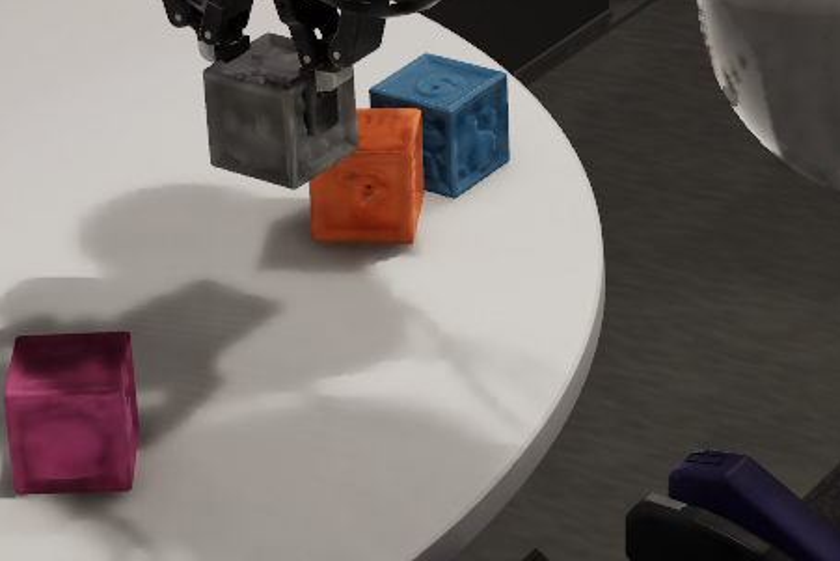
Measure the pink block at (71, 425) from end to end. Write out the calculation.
Physical span ≈ 7.4 cm
Opposite edges: (68, 333), (74, 493)
Apparent span = √((74 − 68)² + (493 − 333)²) = 160 px
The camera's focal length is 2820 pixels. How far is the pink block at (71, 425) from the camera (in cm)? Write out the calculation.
Depth = focal length × physical span / apparent span = 2820 × 7.4 / 160 = 130.4 cm
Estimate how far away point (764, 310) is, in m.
2.876
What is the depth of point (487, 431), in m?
1.302
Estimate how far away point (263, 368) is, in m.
1.370
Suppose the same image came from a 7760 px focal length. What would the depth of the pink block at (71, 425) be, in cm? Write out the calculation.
Depth = focal length × physical span / apparent span = 7760 × 7.4 / 160 = 358.9 cm
